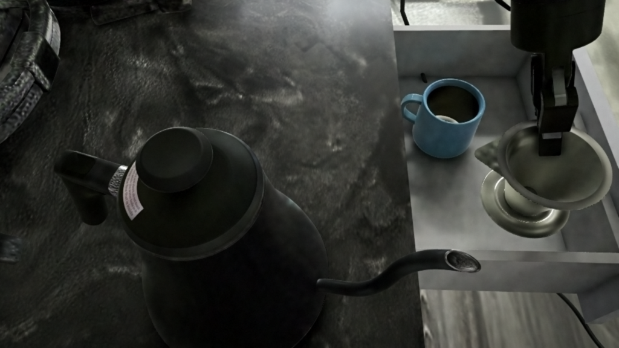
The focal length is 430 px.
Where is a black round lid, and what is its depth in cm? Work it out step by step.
Pixel: (175, 217)
Opposite edges: (117, 192), (263, 192)
Apparent size = 263 − 117 = 146 px
Real size ≈ 7.9 cm
Distance from the camera = focal length × real size ÷ apparent size = 430 × 7.9 ÷ 146 = 23.3 cm
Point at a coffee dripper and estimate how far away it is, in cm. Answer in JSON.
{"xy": [517, 171], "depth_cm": 48.1}
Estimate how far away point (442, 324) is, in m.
1.17
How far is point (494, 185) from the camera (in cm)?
51.2
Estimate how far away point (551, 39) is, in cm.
37.6
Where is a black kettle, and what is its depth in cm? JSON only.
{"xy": [272, 280], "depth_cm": 27.2}
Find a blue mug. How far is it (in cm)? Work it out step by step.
Pixel: (432, 131)
Opposite edges: (412, 134), (484, 100)
Apparent size = √((484 − 412)² + (134 − 100)²) = 80 px
Real size ≈ 10.6 cm
Distance from the camera = focal length × real size ÷ apparent size = 430 × 10.6 ÷ 80 = 57.0 cm
